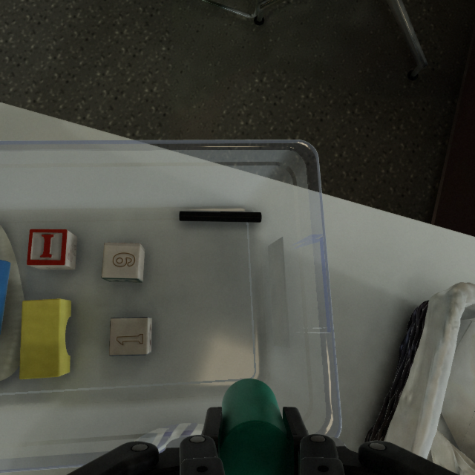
> The wooden cube at (130, 262) within 0.092 m of the fingers' ends?
Nope
> remaining end effector advance to the black marker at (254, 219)?
0.192 m or so.
> Up or down in my own frame, to aim at the yellow block at (38, 316)?
Nudge it up.
> Shift the hand to face the wooden block at (136, 340): how much over and up or down?
0.087 m left and 0.014 m up.
> remaining end effector advance to the wooden block at (136, 340)?
0.149 m ahead.
> So if I just push forward from here, do I pass within 0.05 m of the black marker?
Nope
